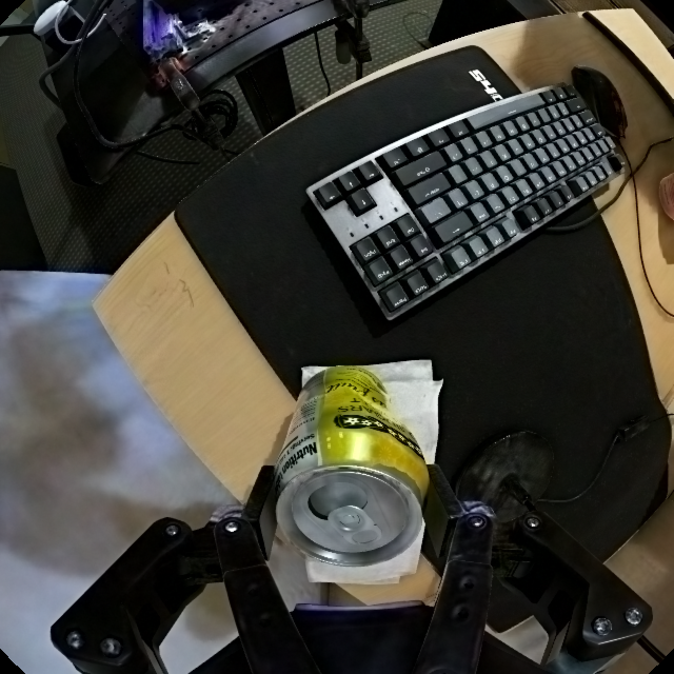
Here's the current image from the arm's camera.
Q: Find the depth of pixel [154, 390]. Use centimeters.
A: roughly 29.1 centimeters
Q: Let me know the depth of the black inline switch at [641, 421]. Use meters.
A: roughly 0.271 meters
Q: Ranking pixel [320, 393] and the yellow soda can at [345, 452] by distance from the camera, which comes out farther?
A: pixel [320, 393]
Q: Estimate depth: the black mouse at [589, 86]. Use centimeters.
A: roughly 21.9 centimeters
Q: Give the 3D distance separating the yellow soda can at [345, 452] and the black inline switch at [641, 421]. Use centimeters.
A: roughly 44.4 centimeters
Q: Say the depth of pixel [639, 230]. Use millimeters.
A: roughly 260 millimeters
